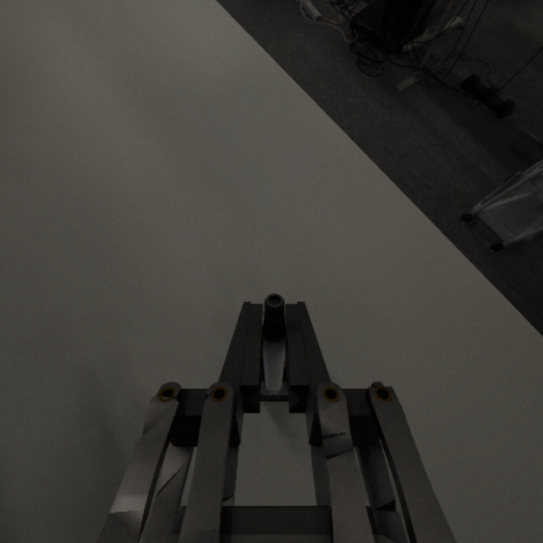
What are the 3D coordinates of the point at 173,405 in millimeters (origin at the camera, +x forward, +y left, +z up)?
(80, 35, -48)

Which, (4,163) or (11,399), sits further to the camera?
(4,163)

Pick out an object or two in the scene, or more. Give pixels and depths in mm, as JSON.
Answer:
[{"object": "white marker", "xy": [273, 359], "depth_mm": 148}]

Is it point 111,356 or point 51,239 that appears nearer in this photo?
point 111,356

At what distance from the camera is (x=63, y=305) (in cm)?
35.4

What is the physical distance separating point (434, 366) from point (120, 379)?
0.457m

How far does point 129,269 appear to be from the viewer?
1.219ft

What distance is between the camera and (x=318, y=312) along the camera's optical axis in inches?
13.89

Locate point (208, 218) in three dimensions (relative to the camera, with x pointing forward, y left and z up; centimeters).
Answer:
(39.8, 10.8, 8.9)

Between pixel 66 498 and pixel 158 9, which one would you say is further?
pixel 158 9

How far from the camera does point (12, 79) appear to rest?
0.487 meters

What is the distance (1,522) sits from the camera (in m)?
0.277

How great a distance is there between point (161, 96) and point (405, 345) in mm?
641

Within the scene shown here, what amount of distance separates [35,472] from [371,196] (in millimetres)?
638

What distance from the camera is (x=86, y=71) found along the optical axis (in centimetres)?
49.5

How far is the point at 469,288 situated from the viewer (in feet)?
1.198

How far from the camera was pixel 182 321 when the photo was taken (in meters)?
0.348

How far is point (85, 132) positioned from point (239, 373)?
0.579m
